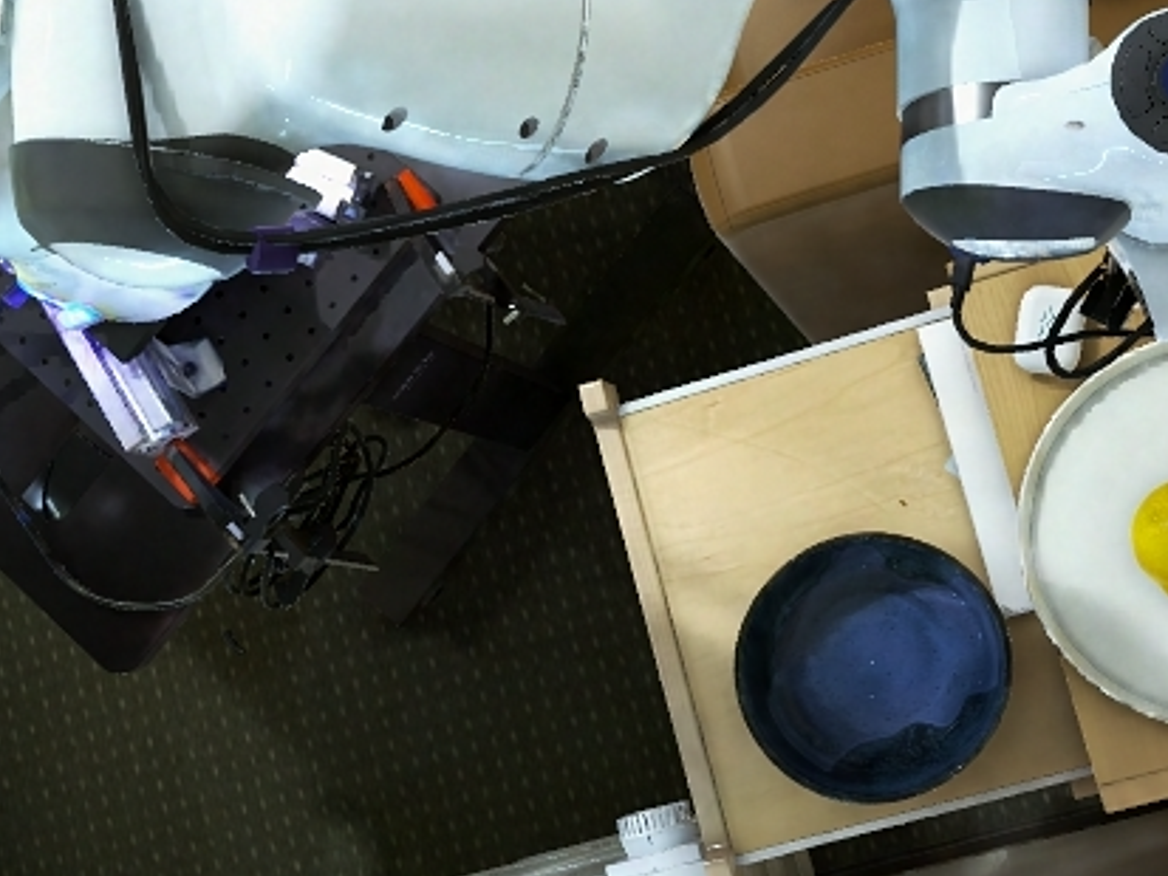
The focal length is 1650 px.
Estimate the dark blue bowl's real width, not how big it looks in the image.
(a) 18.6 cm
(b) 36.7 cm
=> a
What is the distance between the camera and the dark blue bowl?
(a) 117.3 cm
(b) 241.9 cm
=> a
